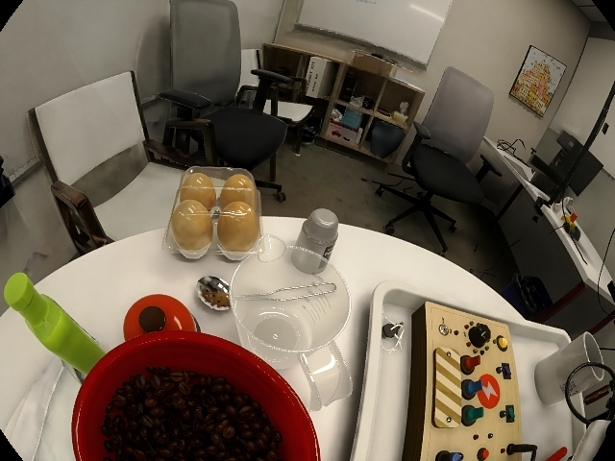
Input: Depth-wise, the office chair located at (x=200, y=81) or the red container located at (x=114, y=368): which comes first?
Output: Should be the red container.
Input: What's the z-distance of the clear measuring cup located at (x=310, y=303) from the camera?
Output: Depth: 21.9 centimetres.
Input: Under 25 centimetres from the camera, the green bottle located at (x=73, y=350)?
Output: Yes.
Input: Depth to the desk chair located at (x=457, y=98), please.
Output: Somewhere near 131.8 centimetres.
